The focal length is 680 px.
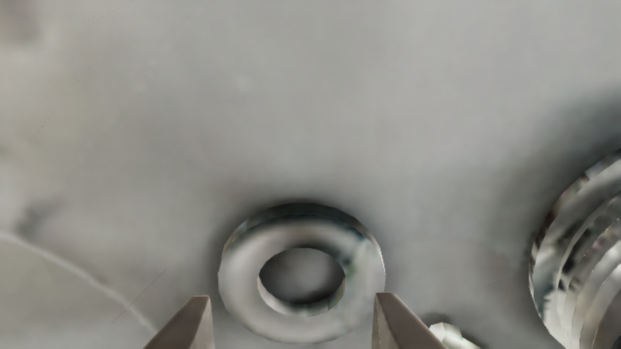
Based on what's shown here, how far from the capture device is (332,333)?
0.450 feet

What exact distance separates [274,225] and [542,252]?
5.1 centimetres

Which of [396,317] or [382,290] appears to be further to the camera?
[382,290]

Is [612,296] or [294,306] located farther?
[294,306]

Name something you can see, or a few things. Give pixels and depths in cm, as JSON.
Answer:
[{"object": "grey spacer washer", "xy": [238, 257], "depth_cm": 12.7}]

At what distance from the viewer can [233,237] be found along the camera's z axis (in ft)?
0.415

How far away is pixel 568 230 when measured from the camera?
125 mm

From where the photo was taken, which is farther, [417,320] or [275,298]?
[275,298]

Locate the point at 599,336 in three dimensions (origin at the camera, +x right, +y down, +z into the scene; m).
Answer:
(0.047, 0.026, 0.110)

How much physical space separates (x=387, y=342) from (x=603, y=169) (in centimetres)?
5.4

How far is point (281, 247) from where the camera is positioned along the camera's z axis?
0.126m

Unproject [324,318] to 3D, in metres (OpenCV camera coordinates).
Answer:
(0.003, 0.028, 0.135)

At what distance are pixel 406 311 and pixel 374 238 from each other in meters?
0.029

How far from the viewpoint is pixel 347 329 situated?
13.6 centimetres

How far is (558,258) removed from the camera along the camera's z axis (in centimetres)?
12.8

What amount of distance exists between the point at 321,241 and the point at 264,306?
0.062 ft

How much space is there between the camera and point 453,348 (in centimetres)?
13.6

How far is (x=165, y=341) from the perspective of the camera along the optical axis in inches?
3.58
